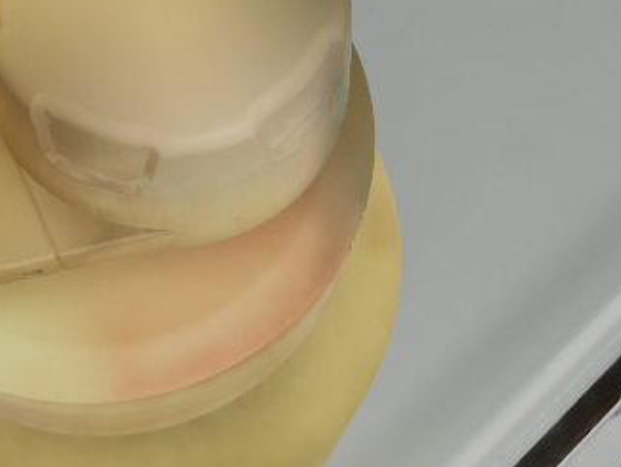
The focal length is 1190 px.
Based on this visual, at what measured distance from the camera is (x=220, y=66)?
121mm

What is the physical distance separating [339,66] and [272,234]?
0.91 inches

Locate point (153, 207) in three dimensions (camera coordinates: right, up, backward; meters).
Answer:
(-0.017, 0.003, -0.128)

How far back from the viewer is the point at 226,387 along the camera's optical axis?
14.6cm

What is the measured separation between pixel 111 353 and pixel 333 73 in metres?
0.040

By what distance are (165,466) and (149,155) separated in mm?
58

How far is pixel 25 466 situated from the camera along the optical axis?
16.1 cm

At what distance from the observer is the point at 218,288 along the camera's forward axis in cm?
13.8

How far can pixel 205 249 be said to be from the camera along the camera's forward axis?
0.457 feet

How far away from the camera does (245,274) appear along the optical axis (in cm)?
13.9

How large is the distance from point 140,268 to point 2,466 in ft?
0.141

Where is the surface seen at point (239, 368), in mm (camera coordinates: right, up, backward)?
(-8, -16, -140)

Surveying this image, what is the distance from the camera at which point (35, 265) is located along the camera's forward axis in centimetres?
13.1

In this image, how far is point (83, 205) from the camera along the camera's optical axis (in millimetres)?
132

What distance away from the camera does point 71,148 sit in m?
0.123

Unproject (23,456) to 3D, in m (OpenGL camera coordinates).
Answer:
(-0.039, -0.031, -0.161)

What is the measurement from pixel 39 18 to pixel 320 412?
7.5cm
